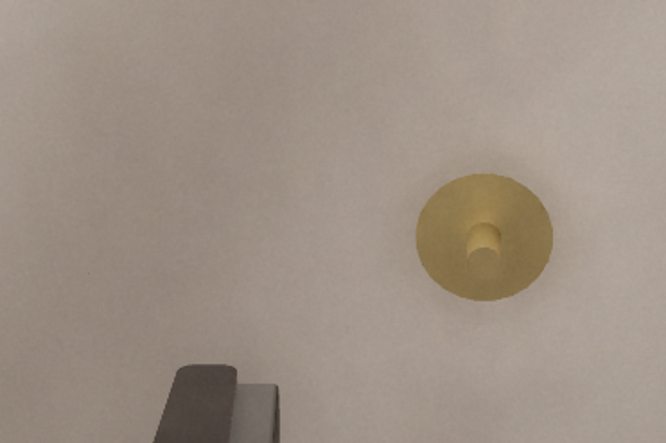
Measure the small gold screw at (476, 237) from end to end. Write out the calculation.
True size ~ 1.2 cm
Opposite edges: (416, 237), (552, 237)
Apparent size = 552 - 416 = 136 px
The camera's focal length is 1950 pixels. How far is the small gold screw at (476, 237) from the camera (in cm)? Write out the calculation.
Depth = focal length * true size / apparent size = 1950 * 1.2 / 136 = 17.2 cm
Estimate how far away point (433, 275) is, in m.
0.17
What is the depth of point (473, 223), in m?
0.17
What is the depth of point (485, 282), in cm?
17.1
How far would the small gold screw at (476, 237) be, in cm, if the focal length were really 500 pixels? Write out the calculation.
Depth = focal length * true size / apparent size = 500 * 1.2 / 136 = 4.4 cm
